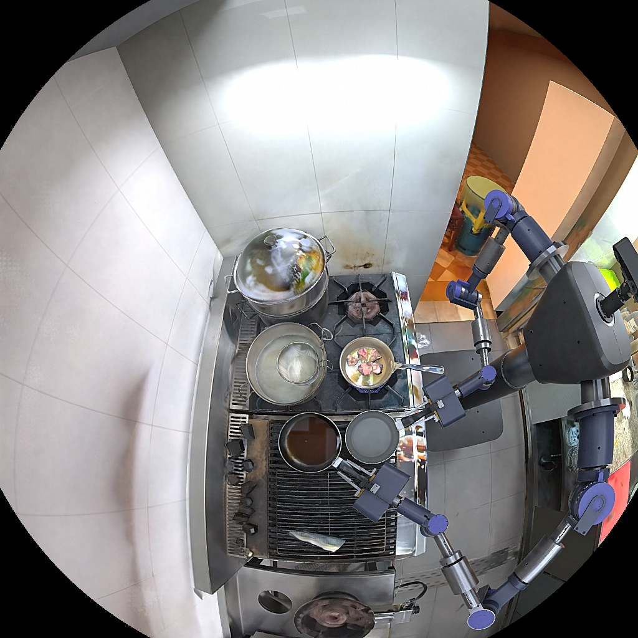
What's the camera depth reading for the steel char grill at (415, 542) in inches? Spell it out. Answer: twenty-four inches
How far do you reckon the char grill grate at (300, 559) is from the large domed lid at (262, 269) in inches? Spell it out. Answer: forty inches
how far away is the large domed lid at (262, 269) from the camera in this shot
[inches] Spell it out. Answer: twenty-nine inches
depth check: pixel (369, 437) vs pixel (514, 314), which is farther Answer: pixel (514, 314)
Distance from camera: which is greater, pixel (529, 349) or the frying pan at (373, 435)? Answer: the frying pan at (373, 435)
